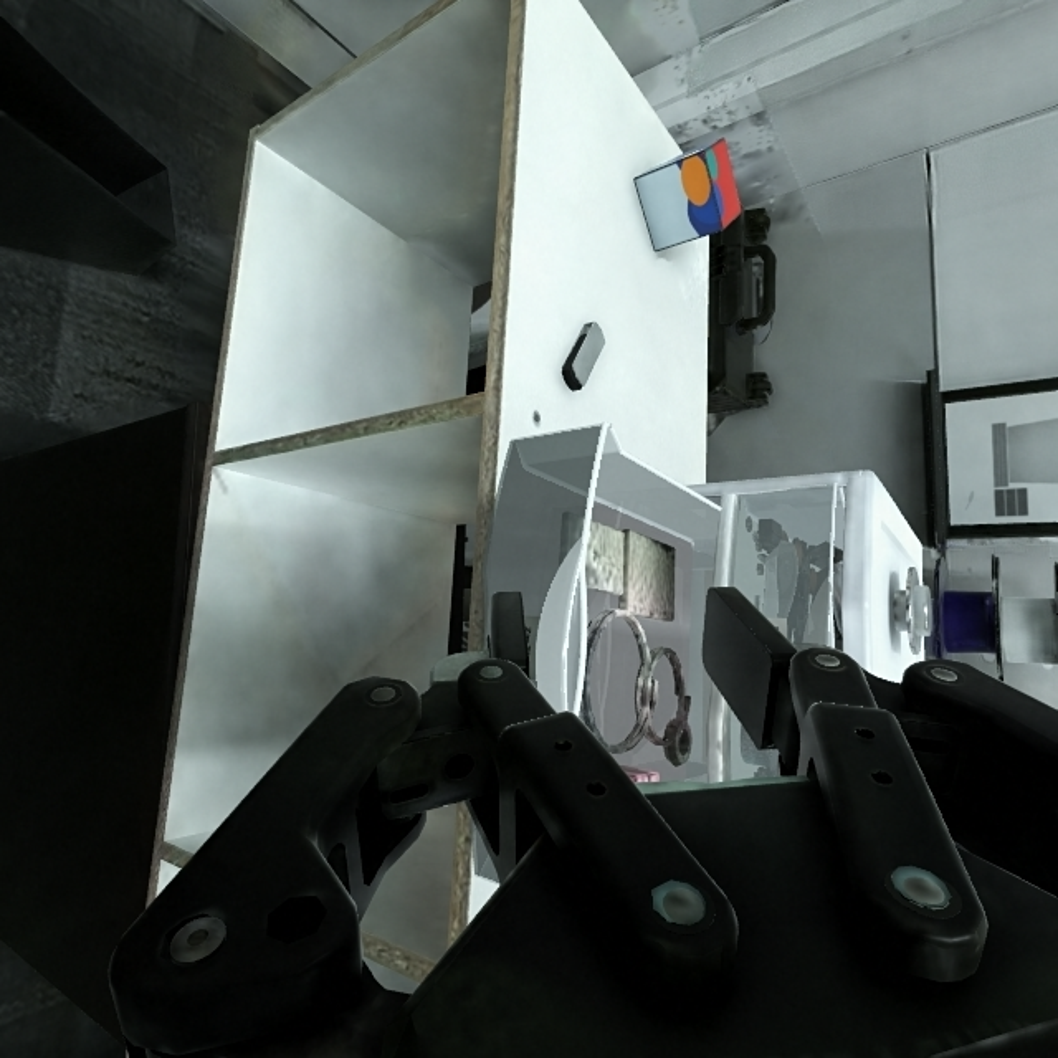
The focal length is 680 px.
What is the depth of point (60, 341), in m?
0.945
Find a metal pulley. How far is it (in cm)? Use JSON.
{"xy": [908, 619], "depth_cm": 32.5}
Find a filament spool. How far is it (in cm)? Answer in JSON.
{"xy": [962, 615], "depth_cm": 96.1}
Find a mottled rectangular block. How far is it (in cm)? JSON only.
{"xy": [642, 586], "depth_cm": 34.6}
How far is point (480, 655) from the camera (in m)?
0.136
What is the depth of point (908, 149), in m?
1.327
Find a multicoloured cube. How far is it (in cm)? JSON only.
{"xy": [686, 190], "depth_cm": 50.7}
